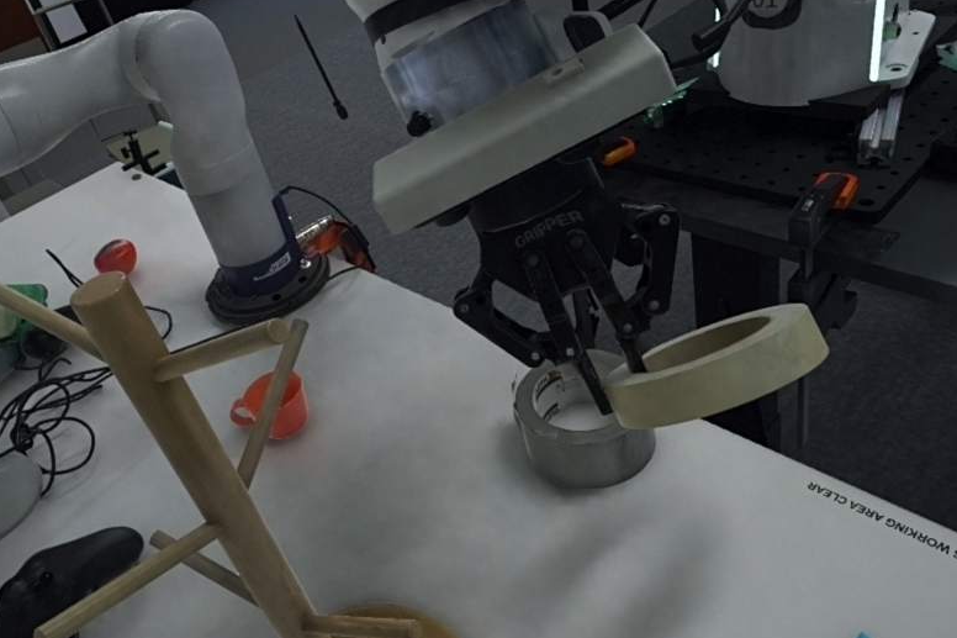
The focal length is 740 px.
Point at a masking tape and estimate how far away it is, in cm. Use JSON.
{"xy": [709, 364], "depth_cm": 36.2}
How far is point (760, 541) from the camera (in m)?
0.49
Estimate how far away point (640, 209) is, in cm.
40.1
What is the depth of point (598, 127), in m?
0.31
